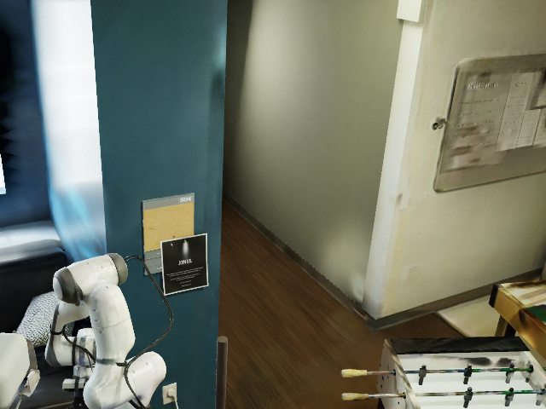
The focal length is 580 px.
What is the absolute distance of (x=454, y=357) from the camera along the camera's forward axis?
9.112 feet

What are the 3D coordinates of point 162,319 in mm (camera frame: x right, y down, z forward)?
(-521, 541, 2742)

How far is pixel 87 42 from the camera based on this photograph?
7.123 ft

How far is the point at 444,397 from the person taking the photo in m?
2.620

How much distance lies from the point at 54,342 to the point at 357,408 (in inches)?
86.21

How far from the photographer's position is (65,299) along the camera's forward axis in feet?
5.461

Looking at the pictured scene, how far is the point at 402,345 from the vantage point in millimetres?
2762

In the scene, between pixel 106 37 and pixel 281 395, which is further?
pixel 281 395

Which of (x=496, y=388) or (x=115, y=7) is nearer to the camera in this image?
(x=115, y=7)

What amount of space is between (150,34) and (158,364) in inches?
47.67

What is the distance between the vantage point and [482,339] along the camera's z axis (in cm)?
283.7

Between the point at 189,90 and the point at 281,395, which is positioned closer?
the point at 189,90

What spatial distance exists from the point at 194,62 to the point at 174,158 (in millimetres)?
404

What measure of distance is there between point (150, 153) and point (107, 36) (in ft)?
1.628

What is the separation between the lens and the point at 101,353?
165.9cm

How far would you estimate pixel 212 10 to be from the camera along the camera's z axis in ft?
7.434

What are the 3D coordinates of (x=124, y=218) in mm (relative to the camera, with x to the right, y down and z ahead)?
(-623, 59, 2433)

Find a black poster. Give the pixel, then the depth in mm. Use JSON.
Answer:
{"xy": [177, 260], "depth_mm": 2630}
